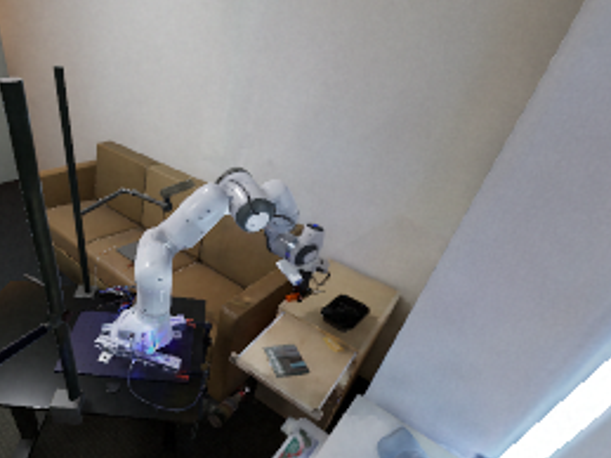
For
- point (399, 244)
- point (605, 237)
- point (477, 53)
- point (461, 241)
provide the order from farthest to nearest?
1. point (399, 244)
2. point (477, 53)
3. point (461, 241)
4. point (605, 237)

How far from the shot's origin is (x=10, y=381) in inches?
35.78

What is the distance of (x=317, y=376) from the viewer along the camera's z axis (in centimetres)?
139.3

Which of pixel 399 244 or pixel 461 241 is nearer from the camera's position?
pixel 461 241

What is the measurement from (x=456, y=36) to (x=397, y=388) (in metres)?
1.255

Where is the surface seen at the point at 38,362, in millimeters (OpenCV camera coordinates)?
(-921, 459, 999)

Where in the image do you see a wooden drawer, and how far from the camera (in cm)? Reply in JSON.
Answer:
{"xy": [322, 369], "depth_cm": 143.3}

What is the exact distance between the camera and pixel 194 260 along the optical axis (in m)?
2.325

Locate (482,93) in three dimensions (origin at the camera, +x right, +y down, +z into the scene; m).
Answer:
(0.558, -0.453, 1.636)

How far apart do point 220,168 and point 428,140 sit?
1.143 meters

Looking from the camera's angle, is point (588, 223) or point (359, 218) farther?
point (359, 218)

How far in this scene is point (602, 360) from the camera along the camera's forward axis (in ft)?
3.126

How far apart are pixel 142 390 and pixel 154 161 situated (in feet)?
6.065

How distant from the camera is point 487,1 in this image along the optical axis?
1560 millimetres

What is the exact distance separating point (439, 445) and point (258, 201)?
926 mm

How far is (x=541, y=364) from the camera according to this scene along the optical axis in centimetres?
100.7

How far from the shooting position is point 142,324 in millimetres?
1085

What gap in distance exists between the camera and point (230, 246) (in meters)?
2.176
